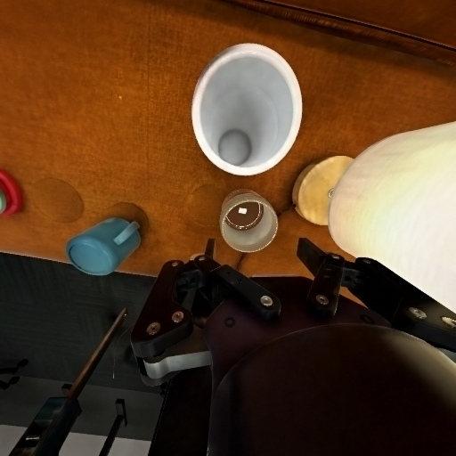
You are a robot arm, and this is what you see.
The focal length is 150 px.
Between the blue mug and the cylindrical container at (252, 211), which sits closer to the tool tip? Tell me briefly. The cylindrical container, it's closer.
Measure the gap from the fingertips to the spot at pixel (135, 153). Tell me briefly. approx 26.5 cm
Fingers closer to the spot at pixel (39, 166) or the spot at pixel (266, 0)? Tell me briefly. closer: the spot at pixel (266, 0)
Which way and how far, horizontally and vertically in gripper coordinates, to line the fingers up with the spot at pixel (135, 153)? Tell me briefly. It's 19.4 cm to the left and 10.5 cm up.
